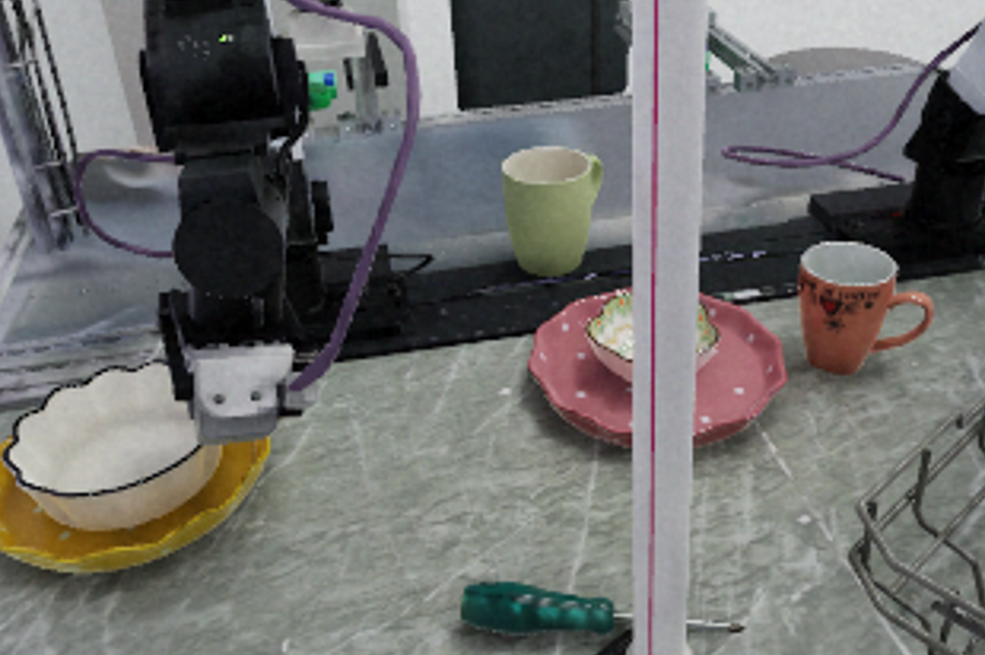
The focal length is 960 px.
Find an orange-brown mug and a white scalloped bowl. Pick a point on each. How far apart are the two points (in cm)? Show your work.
Orange-brown mug: at (834, 271), depth ~ 76.7 cm
White scalloped bowl: at (96, 478), depth ~ 65.5 cm
Difference across the image ~ 55.7 cm
Depth difference = 76.7 - 65.5 = 11.2 cm
Distance = sqrt(difference across the image**2 + depth difference**2) = sqrt(55.7**2 + 11.2**2) = 56.8 cm
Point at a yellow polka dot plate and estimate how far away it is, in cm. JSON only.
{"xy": [55, 545], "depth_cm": 61.3}
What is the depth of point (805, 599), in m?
0.565
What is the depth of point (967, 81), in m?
0.801
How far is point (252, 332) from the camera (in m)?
0.596
